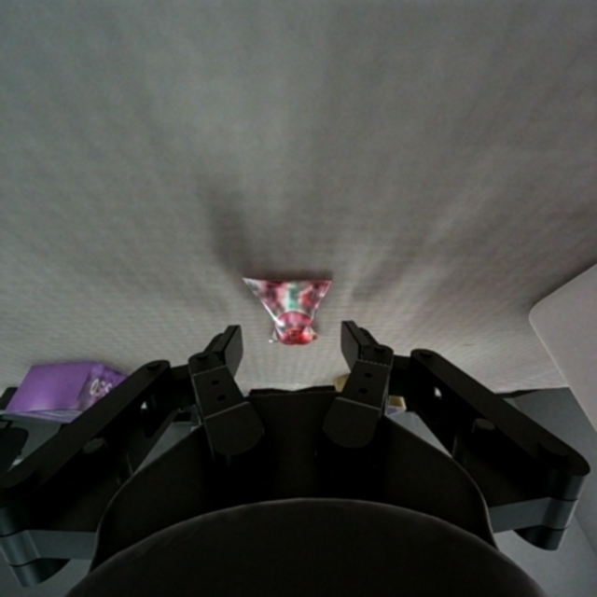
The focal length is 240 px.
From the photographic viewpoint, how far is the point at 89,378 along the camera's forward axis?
230 mm

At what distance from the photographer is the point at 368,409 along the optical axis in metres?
0.062

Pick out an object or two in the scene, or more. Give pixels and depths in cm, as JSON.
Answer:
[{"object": "red candy packet", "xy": [298, 298], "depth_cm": 15.1}]

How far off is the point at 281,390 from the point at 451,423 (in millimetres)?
60

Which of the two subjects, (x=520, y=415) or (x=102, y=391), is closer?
(x=520, y=415)

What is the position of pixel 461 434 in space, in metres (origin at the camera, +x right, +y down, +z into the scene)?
(0.049, 0.041, 0.072)

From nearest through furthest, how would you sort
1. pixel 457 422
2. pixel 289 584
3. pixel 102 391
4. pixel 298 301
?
1. pixel 289 584
2. pixel 457 422
3. pixel 298 301
4. pixel 102 391

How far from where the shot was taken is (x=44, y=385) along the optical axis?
8.92 inches

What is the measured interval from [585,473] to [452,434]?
0.032 meters

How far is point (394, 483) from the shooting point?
52mm

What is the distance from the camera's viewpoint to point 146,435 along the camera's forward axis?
0.089 m

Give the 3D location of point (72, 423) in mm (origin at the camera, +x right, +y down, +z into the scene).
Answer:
(-67, 37, 70)

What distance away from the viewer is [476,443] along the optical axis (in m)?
0.066

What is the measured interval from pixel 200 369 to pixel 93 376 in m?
0.220

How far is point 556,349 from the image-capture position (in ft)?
0.529

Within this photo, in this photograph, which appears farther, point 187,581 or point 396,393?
point 396,393

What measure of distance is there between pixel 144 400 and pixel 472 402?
110 mm

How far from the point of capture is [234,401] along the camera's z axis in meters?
0.070
